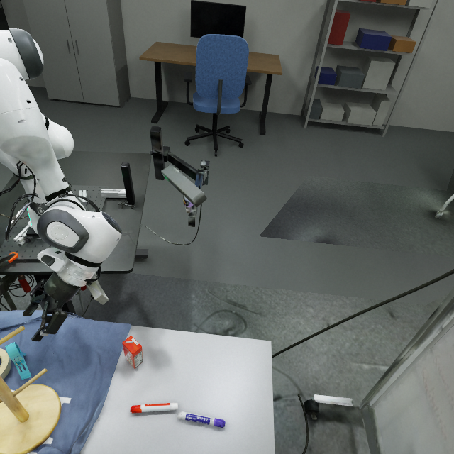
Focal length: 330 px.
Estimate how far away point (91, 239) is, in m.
0.78
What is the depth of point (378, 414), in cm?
141.9
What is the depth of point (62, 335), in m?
1.00
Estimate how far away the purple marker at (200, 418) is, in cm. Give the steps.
Real size ≈ 9.4 cm
Endpoints: (178, 414), (214, 421)
Apparent size = √((214 − 178)² + (421 − 414)²) = 37 px
Depth = focal length × real size ÷ apparent size = 330 × 9.4 ÷ 37 = 83.8 cm
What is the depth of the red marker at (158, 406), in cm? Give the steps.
Real size ≈ 9.6 cm
Endpoints: (140, 408), (177, 406)
Apparent size = √((177 − 140)² + (408 − 406)²) = 37 px
Depth = focal length × real size ÷ apparent size = 330 × 9.6 ÷ 37 = 85.6 cm
